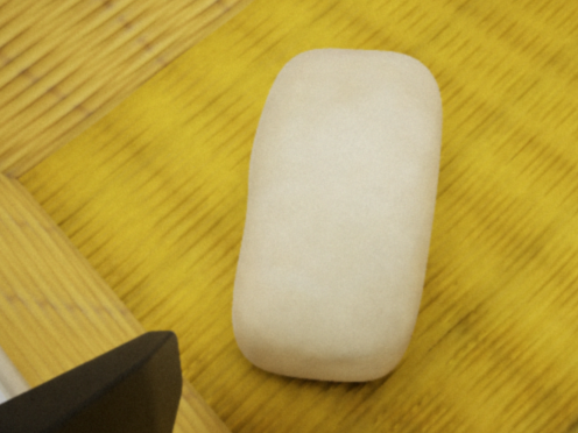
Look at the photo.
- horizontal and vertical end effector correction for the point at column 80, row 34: 11.9 centimetres to the left, 4.0 centimetres up
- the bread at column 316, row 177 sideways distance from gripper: 2.2 centimetres to the left
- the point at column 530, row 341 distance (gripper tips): 12.1 centimetres
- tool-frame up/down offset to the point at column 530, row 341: 4.9 centimetres down
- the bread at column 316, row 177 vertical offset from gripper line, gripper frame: 0.2 centimetres up
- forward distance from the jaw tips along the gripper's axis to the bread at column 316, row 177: 10.5 centimetres
